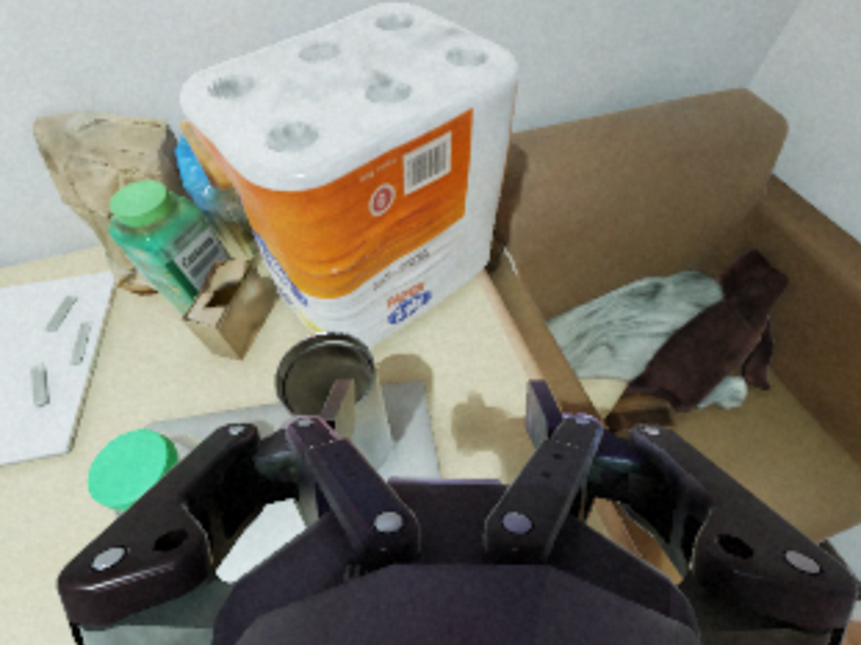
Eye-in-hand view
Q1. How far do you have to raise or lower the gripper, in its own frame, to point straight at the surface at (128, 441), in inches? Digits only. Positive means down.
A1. 3.6

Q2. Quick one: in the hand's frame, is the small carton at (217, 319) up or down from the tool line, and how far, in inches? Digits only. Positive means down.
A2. 1.7

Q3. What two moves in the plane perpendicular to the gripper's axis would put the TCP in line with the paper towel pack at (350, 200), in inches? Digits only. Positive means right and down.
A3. (-3.0, -3.7)

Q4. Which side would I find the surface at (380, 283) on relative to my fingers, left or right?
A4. left

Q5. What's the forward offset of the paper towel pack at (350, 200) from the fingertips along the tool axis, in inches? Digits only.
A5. 8.9

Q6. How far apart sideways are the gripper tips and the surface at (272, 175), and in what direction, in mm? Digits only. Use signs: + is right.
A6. -135

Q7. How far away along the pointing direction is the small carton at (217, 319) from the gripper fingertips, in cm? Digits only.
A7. 33.3

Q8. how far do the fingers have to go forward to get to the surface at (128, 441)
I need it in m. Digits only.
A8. 0.124

